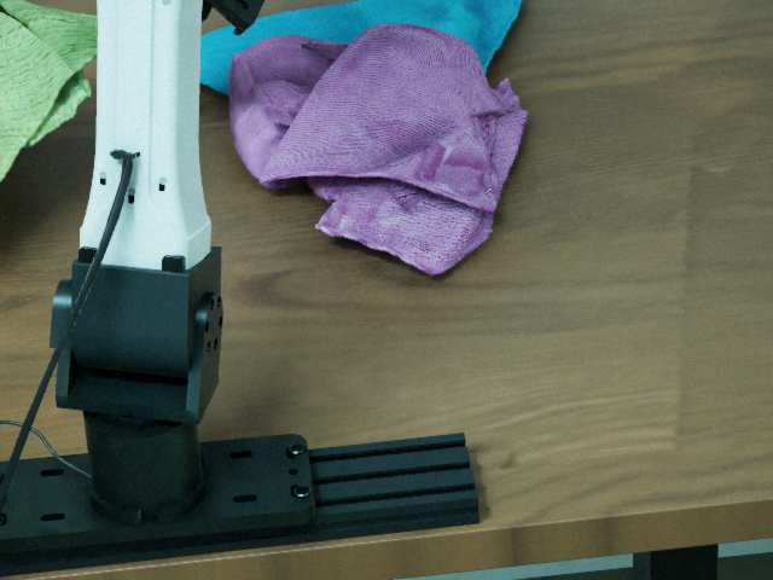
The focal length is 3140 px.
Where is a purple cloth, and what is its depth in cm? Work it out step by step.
Pixel: (393, 110)
Edges: (314, 87), (497, 201)
Apparent span = √((497 − 314)² + (201 − 87)²) = 216 px
Real span ≈ 14.8 cm
Depth = focal length × real span / apparent span = 3140 × 14.8 / 216 = 215.1 cm
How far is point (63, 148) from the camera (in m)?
2.120
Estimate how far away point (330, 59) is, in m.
2.147
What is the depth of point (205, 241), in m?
1.717
